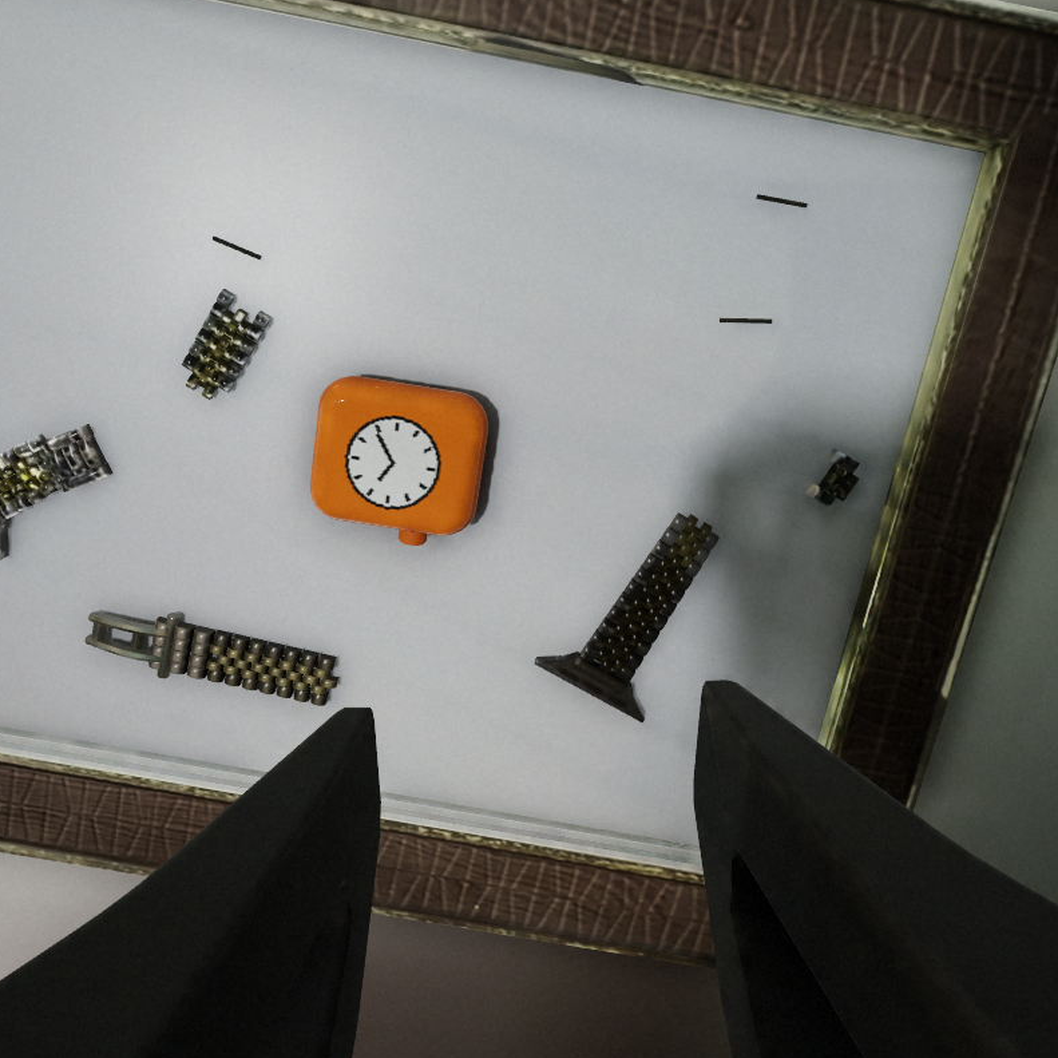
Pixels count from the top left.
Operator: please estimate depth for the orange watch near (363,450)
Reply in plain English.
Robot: The camera is 20.5 cm from the orange watch near (363,450).
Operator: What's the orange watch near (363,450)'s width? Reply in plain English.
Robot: roughly 4.0 cm
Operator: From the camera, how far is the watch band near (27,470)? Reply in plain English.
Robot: It's 21.6 cm away.
